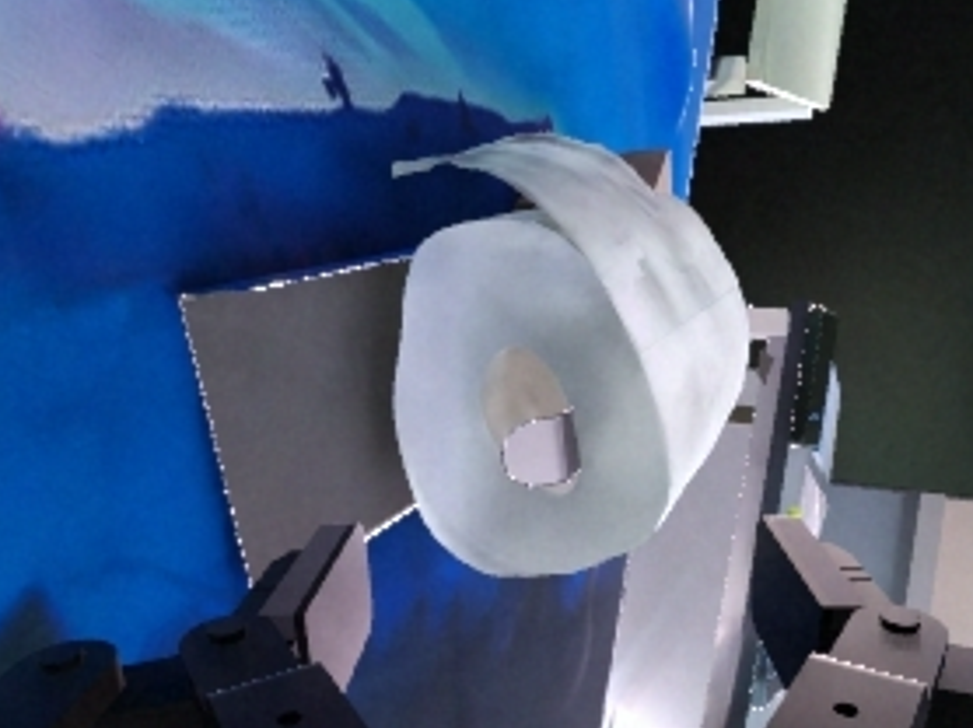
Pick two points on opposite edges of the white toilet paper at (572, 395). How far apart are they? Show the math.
Actual size ≈ 15.1 cm
Edges: (569, 136), (574, 569)
Size in pixels = √((574 - 569)² + (569 - 136)²) = 433 px
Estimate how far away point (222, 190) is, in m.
0.218
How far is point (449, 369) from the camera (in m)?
0.255
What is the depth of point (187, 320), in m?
0.212
